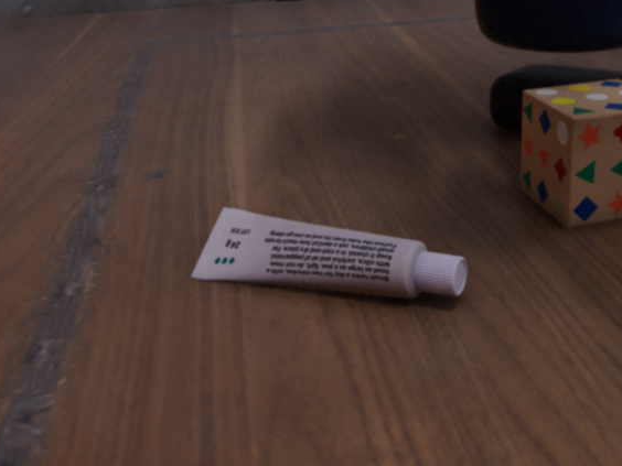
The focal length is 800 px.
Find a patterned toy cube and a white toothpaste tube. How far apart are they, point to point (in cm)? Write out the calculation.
Patterned toy cube: at (583, 149), depth ≈ 37.9 cm
White toothpaste tube: at (264, 241), depth ≈ 35.6 cm
Difference across the image ≈ 15.3 cm
Depth difference = 37.9 - 35.6 = 2.3 cm
Total distance = √(difference across the image² + depth difference²) = √(15.3² + 2.3²) = 15.5 cm
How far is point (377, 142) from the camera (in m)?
0.53
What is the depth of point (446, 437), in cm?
25.6
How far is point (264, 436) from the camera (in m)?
0.26
